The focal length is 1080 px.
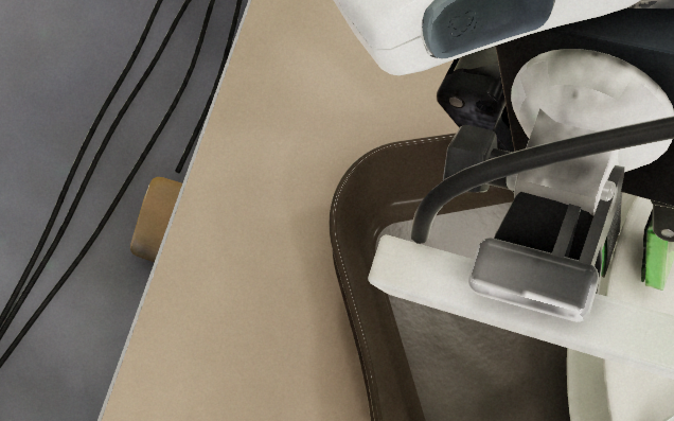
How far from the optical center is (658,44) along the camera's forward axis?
24.6cm

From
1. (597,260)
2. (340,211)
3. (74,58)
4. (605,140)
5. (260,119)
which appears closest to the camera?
(605,140)

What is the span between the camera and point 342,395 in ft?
1.368

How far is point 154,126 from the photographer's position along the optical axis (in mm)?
1422

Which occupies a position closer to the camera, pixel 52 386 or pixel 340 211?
pixel 340 211

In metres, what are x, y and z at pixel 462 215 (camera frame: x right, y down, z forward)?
(0.052, 0.002, 0.444)

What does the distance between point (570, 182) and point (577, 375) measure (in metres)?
0.177

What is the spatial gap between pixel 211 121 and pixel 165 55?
41.47 inches

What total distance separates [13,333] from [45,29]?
0.410m

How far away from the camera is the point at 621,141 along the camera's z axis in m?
0.230

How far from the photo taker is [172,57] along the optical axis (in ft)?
4.814

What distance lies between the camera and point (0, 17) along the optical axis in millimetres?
1411

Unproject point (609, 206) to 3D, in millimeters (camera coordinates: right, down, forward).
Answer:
(64, -1, 250)

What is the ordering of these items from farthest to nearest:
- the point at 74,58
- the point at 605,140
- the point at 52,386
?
1. the point at 74,58
2. the point at 52,386
3. the point at 605,140

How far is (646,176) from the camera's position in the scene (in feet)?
0.936

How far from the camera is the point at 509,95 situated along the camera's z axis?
28.7 cm

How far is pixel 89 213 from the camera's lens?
4.436ft

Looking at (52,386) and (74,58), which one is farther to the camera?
(74,58)

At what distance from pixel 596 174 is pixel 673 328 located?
3.9 cm

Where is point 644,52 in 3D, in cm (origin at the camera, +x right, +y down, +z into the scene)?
(7.1, -3.6, 24.7)

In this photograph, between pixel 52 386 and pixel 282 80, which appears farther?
pixel 52 386

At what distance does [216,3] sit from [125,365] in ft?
3.873
